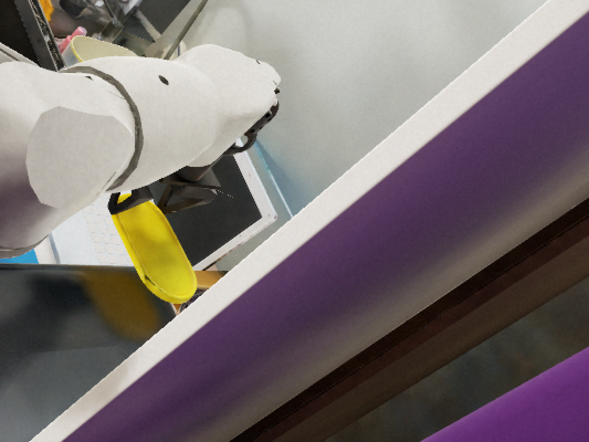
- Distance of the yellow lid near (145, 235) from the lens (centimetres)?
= 88.8
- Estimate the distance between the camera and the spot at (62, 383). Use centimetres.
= 72.6
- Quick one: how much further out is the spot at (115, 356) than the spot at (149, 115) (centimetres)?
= 28.2
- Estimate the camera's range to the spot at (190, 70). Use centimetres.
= 62.0
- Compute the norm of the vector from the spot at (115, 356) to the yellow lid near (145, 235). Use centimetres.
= 16.3
